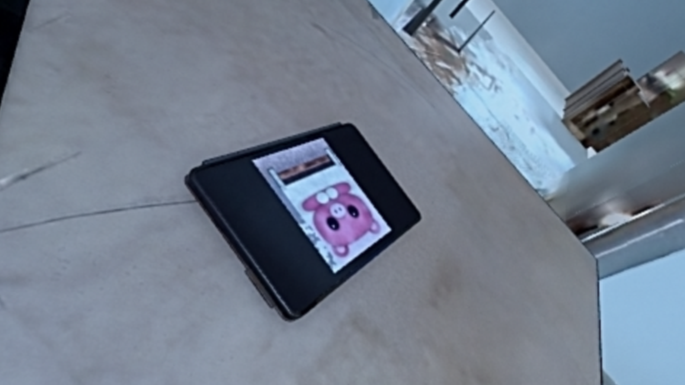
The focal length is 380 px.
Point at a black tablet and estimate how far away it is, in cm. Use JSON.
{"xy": [352, 205], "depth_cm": 44.0}
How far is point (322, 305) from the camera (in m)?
0.37
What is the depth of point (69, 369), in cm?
23.7
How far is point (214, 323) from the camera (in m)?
0.30
